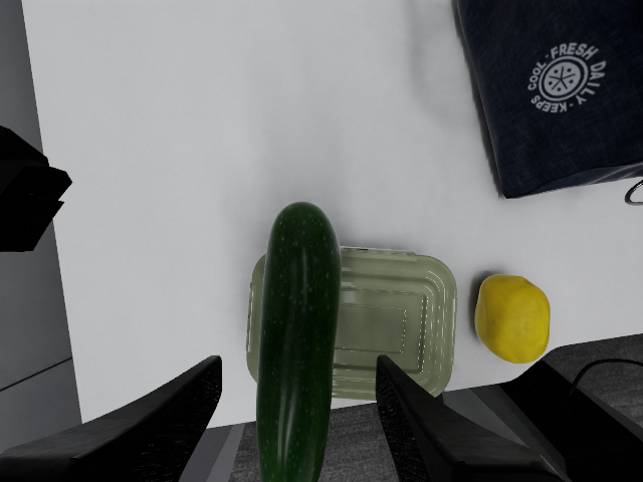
Relative to the camera, the green cucumber at <308, 382> sits at a depth of 11.7 centimetres.
Measured point to point, the green cucumber at <308, 382> and the yellow fruit at <500, 326> are 15.5 centimetres apart.
The camera is separated from the point at <191, 205> by 21.5 centimetres.
Between the point at <410, 400> and the point at <113, 352>, the object deeper in the scene is the point at <113, 352>.
Seen from the camera, the yellow fruit at <500, 326> lies at a depth of 17.6 centimetres.
